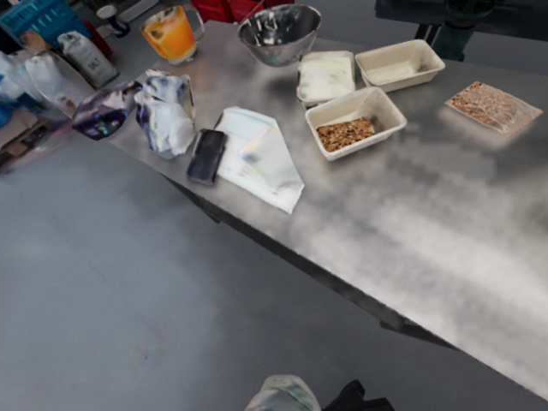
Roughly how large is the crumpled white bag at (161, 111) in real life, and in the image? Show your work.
True size: about 20.2 cm
Opposite edges: (154, 76), (171, 158)
Size in pixels = sqrt((171 - 154)^2 + (158 - 76)^2) = 84 px
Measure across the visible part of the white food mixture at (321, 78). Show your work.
True size: about 11.6 cm
Opposite edges: (301, 80), (351, 76)
Size in pixels = sqrt((351 - 301)^2 + (80 - 76)^2) = 50 px
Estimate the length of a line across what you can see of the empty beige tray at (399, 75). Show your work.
True size: about 18.2 cm
Opposite edges: (362, 75), (439, 58)
Size in pixels = sqrt((439 - 362)^2 + (75 - 58)^2) = 79 px
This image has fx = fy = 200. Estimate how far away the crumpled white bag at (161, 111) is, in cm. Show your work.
Distance = focal length * true size / size in pixels = 200 * 20.2 / 84 = 48.1 cm
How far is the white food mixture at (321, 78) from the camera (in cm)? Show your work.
Distance = focal length * true size / size in pixels = 200 * 11.6 / 50 = 46.4 cm
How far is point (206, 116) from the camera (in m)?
0.56
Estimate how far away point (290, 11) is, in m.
0.61
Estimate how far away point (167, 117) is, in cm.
44.3
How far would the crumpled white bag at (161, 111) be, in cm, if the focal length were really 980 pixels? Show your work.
Distance = focal length * true size / size in pixels = 980 * 20.2 / 84 = 235.7 cm
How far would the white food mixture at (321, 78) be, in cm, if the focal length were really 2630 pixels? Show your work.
Distance = focal length * true size / size in pixels = 2630 * 11.6 / 50 = 610.2 cm
